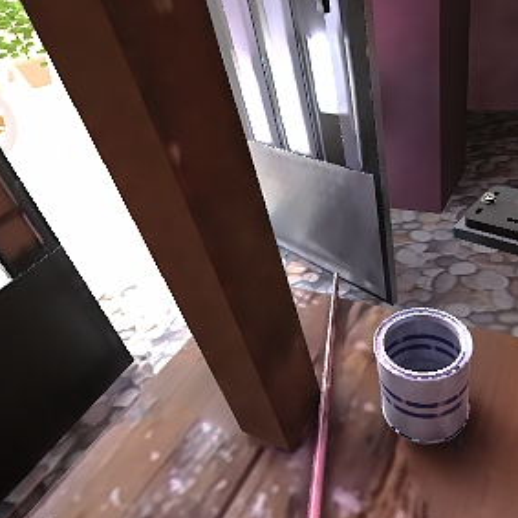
End to end, the blue striped white can near 427,377 spans about 8.4 cm.
The true width of the blue striped white can near 427,377 is 5.1 cm.
The distance from the camera to the long thin rod near 317,473 comes out to 26.6 cm.
The distance from the camera to the blue striped white can near 427,377 is 24.1 cm.
